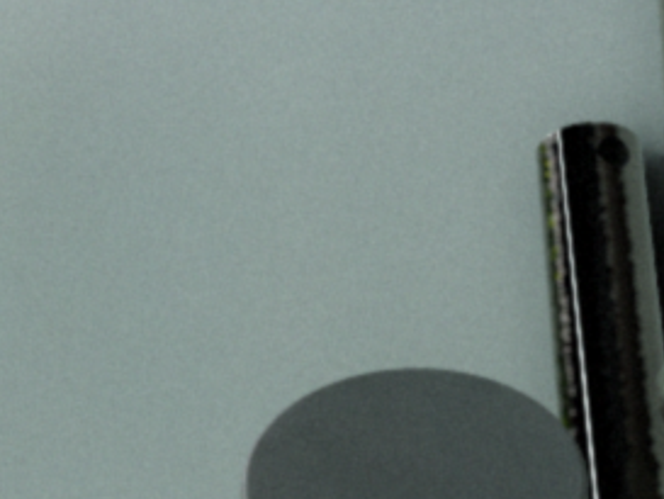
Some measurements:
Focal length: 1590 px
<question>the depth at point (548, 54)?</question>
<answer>about 0.226 meters</answer>
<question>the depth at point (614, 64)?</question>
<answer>about 0.215 meters</answer>
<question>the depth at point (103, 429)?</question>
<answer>about 0.291 meters</answer>
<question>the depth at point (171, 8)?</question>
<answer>about 0.312 meters</answer>
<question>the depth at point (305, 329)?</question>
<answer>about 0.252 meters</answer>
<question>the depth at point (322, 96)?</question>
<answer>about 0.266 meters</answer>
